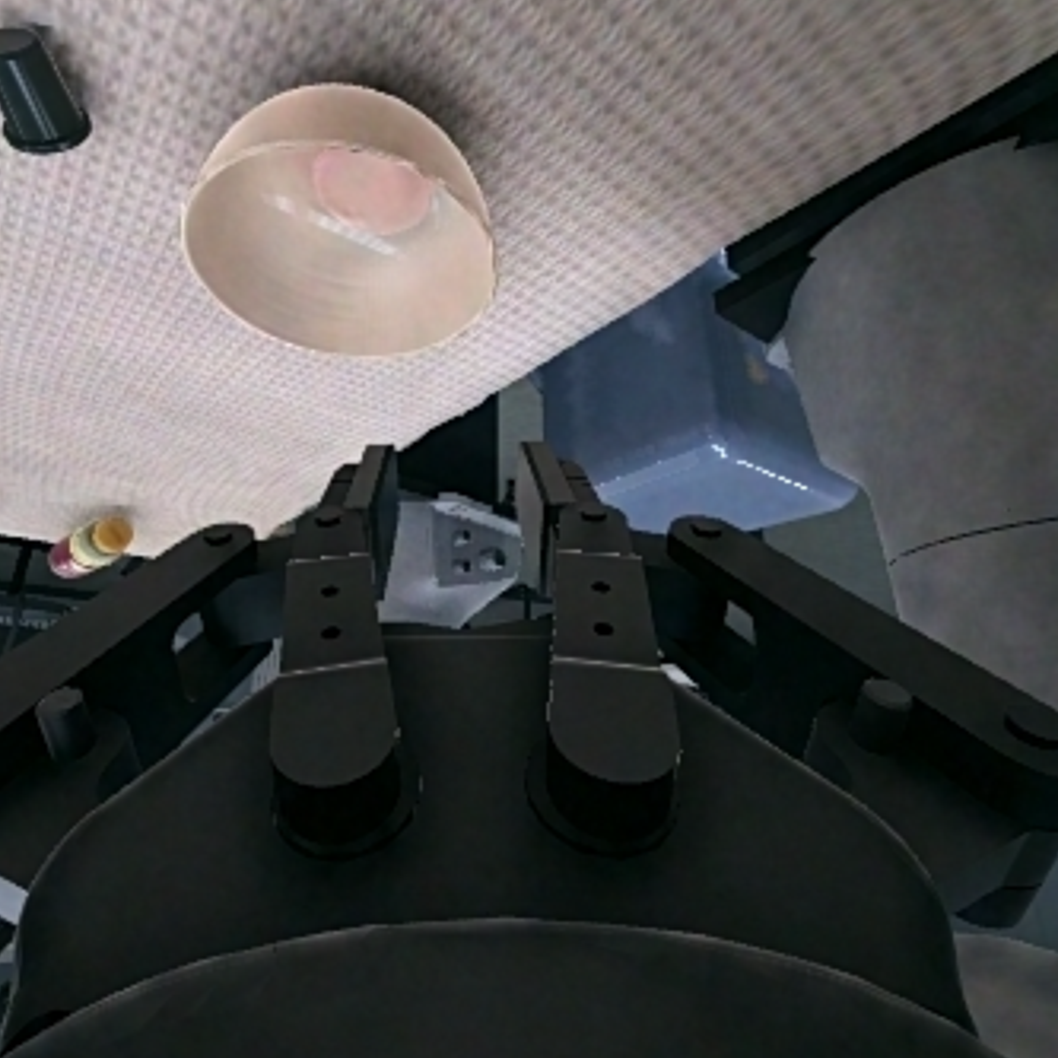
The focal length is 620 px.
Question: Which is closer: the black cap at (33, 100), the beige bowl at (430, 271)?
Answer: The black cap

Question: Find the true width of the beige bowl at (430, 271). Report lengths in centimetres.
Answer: 11.5 centimetres

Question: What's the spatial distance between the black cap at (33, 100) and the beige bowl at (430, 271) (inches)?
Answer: 6.0 inches

